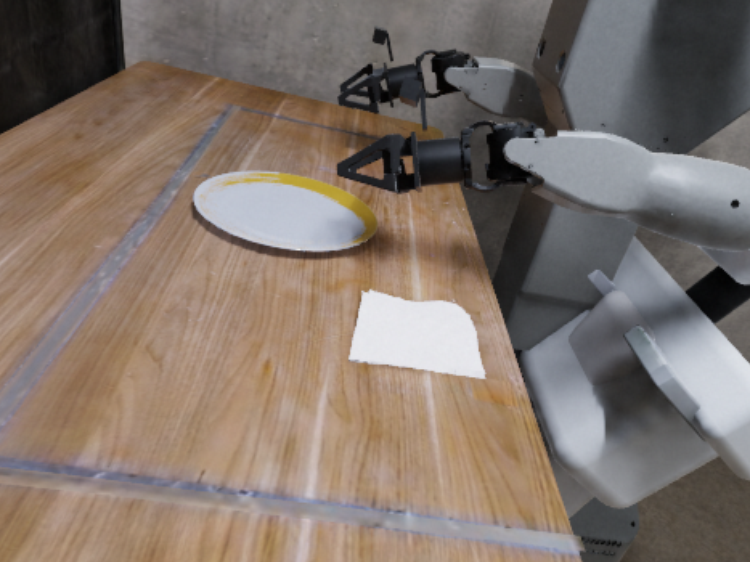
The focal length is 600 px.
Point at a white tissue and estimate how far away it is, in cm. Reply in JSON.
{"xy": [426, 347], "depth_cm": 67.2}
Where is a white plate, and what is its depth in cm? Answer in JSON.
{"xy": [296, 214], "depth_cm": 89.1}
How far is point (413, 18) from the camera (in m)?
1.414
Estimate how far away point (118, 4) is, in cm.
130.3
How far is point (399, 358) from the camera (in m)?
0.641
